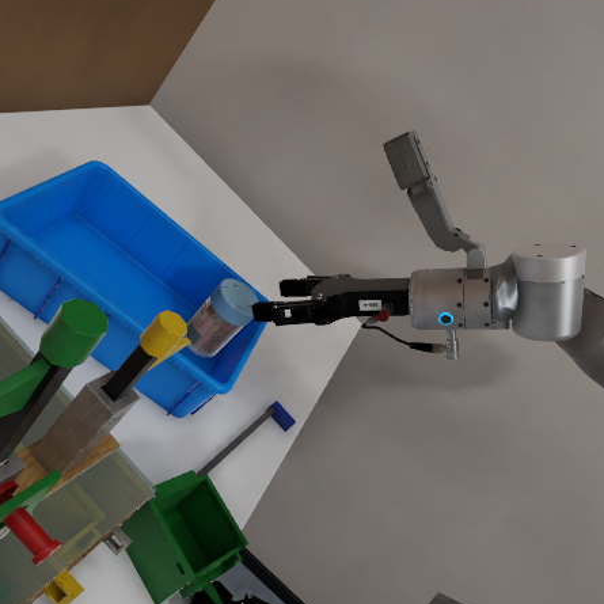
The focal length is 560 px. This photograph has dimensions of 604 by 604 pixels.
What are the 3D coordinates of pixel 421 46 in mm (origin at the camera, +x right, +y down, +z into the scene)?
(163, -342, 778)

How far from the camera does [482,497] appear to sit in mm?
960

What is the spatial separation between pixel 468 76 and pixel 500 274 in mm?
403

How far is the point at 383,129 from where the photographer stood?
82.9cm

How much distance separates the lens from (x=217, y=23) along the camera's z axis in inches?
34.14

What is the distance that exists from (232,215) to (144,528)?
563 millimetres

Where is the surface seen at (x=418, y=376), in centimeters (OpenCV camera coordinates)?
(19.8, 12.7, 93.0)

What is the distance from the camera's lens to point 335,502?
107.6cm

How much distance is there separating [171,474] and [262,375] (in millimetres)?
199

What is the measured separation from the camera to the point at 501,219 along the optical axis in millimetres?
808

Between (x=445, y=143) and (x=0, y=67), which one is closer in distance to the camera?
(x=0, y=67)

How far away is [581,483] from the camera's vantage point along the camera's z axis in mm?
888

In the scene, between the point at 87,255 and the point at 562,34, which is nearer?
the point at 87,255

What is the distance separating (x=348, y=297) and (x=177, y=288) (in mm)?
224

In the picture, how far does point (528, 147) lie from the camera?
0.77 meters

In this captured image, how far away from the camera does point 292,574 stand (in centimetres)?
117.9

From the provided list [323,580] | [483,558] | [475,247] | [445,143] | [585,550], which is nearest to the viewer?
[475,247]
